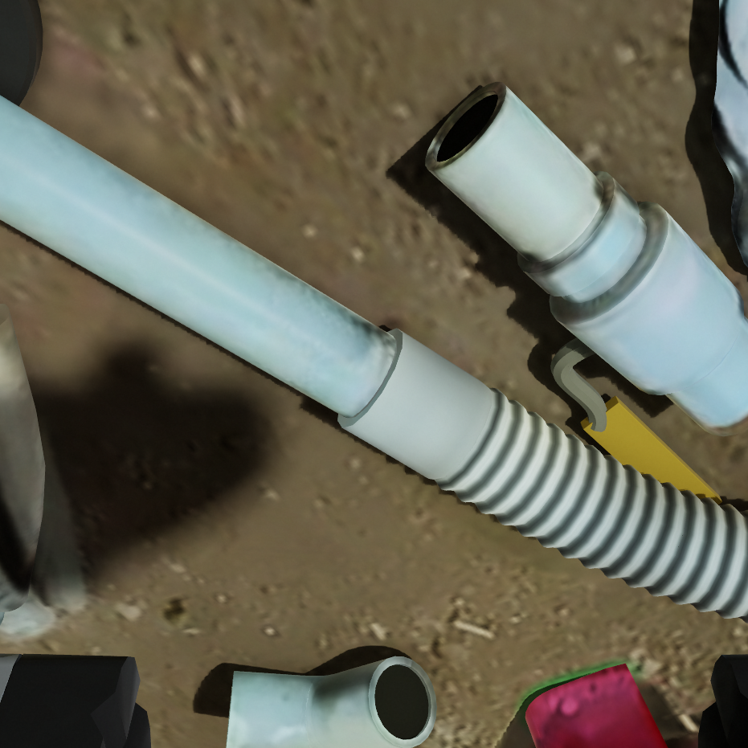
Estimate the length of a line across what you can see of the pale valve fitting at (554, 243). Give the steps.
True size ≈ 12.9 cm
Opposite edges: (444, 122), (730, 435)
Apparent size = sqrt((730 - 444)^2 + (435 - 122)^2) = 424 px
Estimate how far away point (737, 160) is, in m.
0.297
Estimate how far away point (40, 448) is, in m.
0.382
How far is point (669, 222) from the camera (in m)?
0.303
